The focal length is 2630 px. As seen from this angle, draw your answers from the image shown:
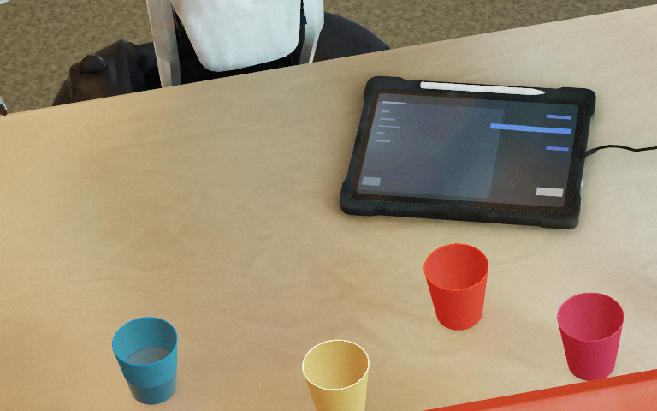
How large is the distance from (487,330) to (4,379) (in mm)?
596

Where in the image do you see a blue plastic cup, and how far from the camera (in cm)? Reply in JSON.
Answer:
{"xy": [154, 378], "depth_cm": 313.4}

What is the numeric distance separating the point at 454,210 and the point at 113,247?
1.447 feet

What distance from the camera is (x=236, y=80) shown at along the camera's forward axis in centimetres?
358.7

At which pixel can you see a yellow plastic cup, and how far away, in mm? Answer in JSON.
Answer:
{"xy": [347, 362], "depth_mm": 3133}

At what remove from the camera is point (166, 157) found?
3.488 meters

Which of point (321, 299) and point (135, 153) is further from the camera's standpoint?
point (135, 153)

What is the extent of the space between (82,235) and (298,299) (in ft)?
1.025

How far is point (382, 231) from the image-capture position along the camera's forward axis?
3.356m

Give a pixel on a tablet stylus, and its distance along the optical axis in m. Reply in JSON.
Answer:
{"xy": [424, 86], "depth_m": 3.517}

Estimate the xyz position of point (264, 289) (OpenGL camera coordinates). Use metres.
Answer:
(-0.080, -0.106, -3.300)

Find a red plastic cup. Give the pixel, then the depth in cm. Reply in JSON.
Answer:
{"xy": [455, 266], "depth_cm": 323.3}

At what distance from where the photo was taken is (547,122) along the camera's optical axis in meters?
3.454

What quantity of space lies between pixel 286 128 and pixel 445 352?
1.523 feet

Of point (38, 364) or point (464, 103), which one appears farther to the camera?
point (464, 103)

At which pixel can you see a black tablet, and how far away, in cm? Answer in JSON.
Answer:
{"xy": [510, 169], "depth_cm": 339.5}

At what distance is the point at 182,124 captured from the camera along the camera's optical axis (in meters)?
3.532

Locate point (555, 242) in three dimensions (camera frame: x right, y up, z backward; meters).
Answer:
(0.287, -0.047, -3.317)

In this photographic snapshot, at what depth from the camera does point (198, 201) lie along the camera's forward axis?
3.423m

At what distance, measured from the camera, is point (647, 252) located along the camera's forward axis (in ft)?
10.800

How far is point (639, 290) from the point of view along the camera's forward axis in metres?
3.246

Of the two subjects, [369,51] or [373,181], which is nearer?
[373,181]

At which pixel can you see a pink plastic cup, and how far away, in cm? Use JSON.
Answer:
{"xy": [582, 327], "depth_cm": 316.6}
